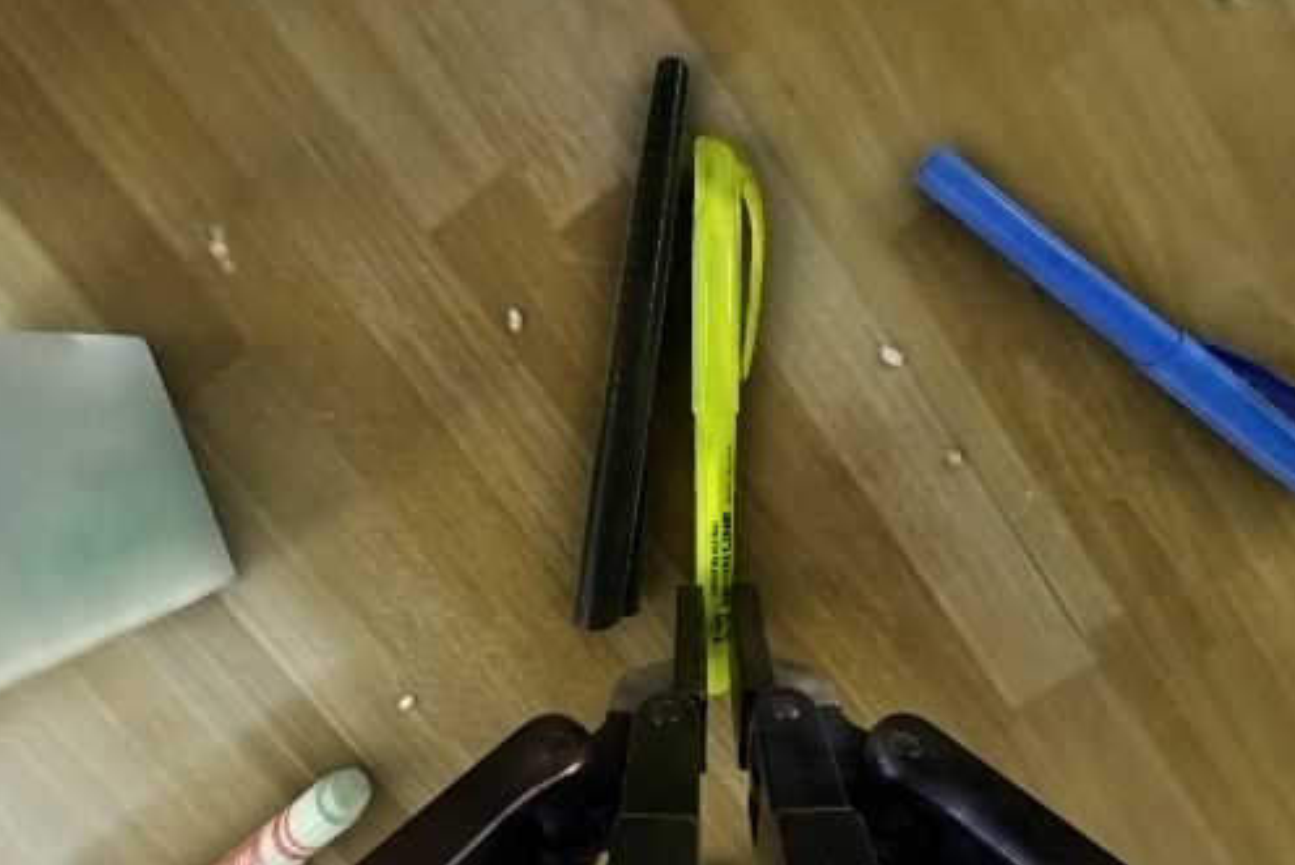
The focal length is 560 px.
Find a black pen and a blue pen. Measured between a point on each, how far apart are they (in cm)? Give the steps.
Black pen: pixel (638, 314), depth: about 13.1 cm
Blue pen: pixel (1092, 296), depth: about 13.2 cm
Difference across the image: about 10.8 cm
Depth difference = 13.2 - 13.1 = 0.1 cm
Total distance = sqrt(difference across the image^2 + depth difference^2) = sqrt(10.8^2 + 0.1^2) = 10.8 cm
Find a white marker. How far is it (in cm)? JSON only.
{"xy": [293, 837], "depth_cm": 14.8}
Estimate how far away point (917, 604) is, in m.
0.154
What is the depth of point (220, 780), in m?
0.163
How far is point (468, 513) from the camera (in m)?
0.150
